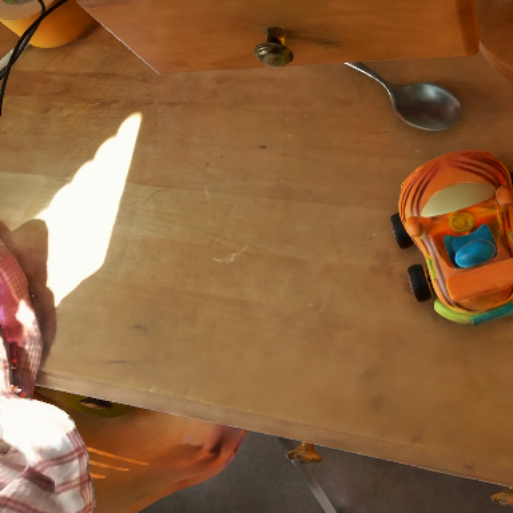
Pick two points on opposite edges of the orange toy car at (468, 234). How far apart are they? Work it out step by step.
Actual span: about 12.0 cm
Edge pixels: (442, 155), (496, 319)
Span in pixels = sqrt((496 - 442)^2 + (319 - 155)^2) = 173 px
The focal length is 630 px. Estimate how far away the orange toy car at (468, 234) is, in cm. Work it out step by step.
Depth = focal length * actual span / span in pixels = 630 * 12.0 / 173 = 43.7 cm
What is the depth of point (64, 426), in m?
0.553
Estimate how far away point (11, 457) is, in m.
0.597
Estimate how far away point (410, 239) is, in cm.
45.9
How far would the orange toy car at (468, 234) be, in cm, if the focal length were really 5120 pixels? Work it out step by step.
Depth = focal length * actual span / span in pixels = 5120 * 12.0 / 173 = 355.1 cm
